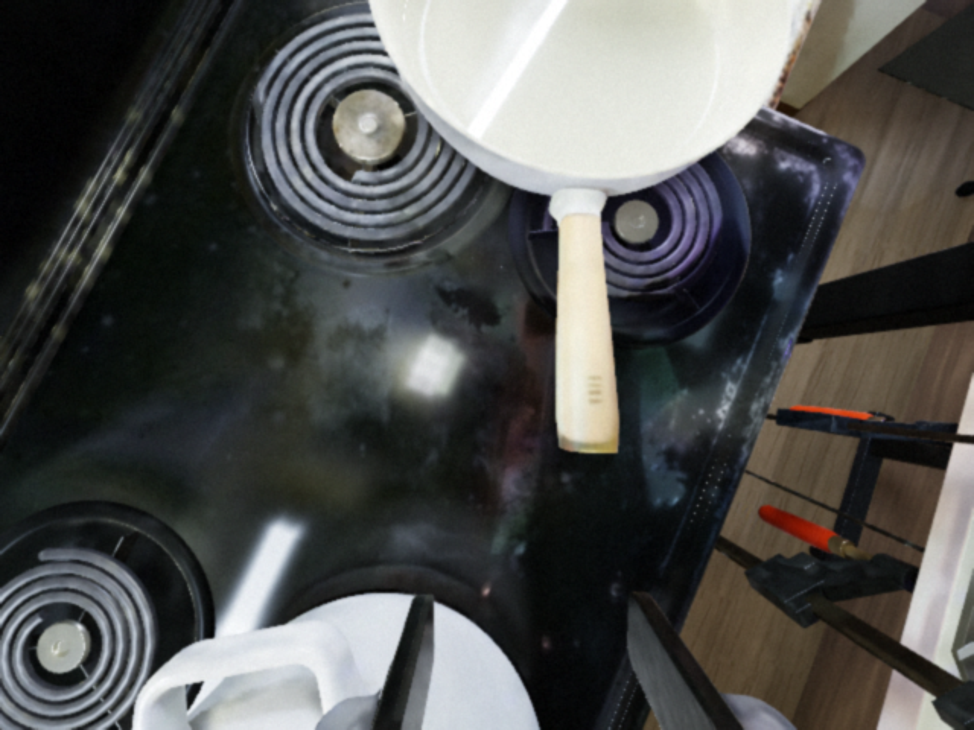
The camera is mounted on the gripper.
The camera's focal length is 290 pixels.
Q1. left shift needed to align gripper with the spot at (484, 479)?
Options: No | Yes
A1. Yes

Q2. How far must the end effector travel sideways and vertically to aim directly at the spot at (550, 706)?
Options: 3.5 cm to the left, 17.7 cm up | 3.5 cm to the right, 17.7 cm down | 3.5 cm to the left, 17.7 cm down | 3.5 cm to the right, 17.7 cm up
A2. 3.5 cm to the right, 17.7 cm down

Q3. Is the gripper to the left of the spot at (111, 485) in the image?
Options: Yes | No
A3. No

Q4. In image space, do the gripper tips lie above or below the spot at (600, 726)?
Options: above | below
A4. above

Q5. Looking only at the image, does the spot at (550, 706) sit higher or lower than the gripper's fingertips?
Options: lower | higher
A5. lower

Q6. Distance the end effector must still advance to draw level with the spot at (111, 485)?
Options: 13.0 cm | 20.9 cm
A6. 13.0 cm

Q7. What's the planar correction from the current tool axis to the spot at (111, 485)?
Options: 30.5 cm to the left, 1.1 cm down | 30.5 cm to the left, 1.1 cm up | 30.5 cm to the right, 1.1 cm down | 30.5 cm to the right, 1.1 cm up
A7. 30.5 cm to the left, 1.1 cm down

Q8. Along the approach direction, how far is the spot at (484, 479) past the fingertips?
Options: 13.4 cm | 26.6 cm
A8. 13.4 cm

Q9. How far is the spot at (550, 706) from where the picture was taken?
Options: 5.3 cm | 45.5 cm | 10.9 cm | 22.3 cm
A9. 22.3 cm

